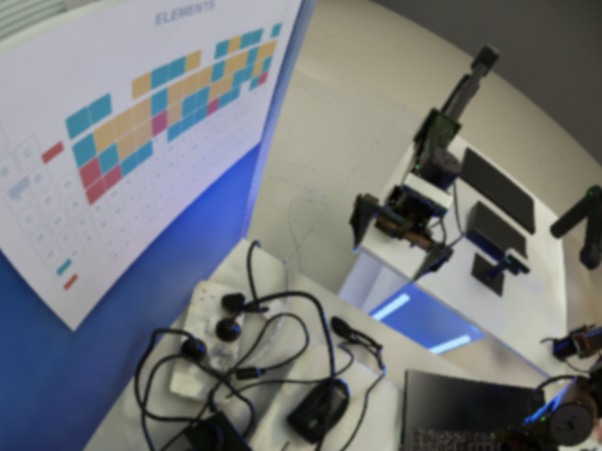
the black computer mouse at pixel x=309, y=414 distance from viewpoint	36.5 centimetres
the spot at pixel x=77, y=408 distance from the black computer mouse at pixel x=309, y=414	28.4 centimetres
camera range to the spot at pixel x=513, y=210	93.7 centimetres
Euclidean the spot at pixel x=268, y=59–the spot at pixel x=34, y=343	31.0 centimetres
